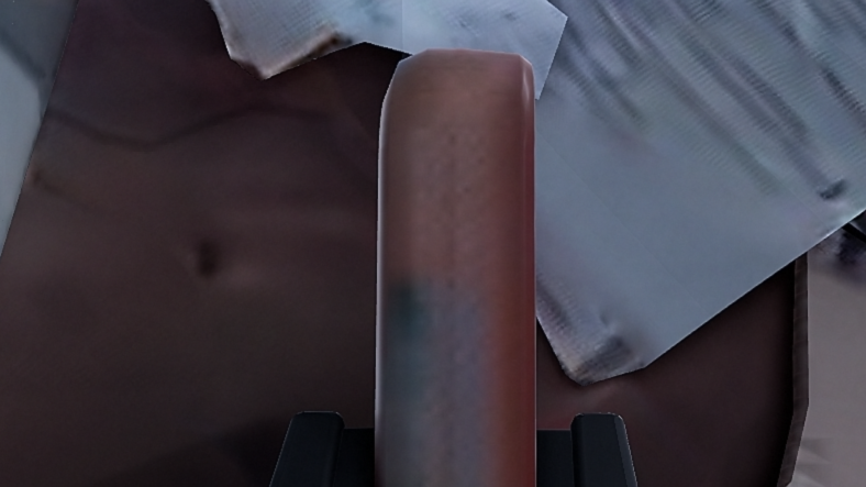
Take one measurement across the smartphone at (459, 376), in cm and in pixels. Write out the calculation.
Real size ≈ 1.2 cm
Endpoints: (376, 375), (536, 377)
Size in pixels = √((536 - 376)² + (377 - 375)²) = 160 px
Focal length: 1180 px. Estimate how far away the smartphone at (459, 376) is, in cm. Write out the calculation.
Depth = focal length · real size / size in pixels = 1180 · 1.2 / 160 = 8.8 cm
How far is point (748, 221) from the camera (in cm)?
26.9
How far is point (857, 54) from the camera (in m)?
0.277
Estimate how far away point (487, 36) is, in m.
0.266
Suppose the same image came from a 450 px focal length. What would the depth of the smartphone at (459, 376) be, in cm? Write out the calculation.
Depth = focal length · real size / size in pixels = 450 · 1.2 / 160 = 3.4 cm
